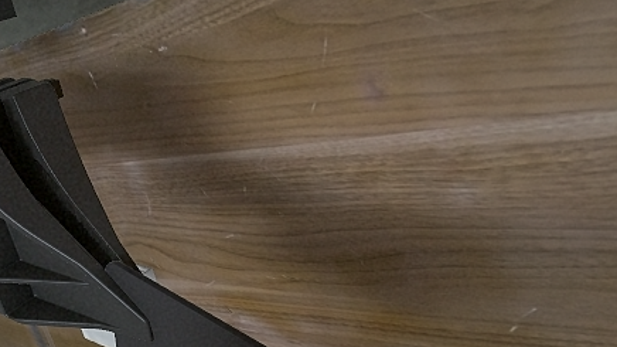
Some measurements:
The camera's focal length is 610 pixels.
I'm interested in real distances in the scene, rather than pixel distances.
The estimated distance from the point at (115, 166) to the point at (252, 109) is 6 inches.
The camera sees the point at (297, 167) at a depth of 15 inches.
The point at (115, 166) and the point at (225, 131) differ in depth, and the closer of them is the point at (225, 131).
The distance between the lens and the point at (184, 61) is 15 inches.
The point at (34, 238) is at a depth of 10 inches.
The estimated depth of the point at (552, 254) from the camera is 12 inches.
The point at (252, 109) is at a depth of 15 inches.
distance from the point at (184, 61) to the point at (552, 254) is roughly 10 inches
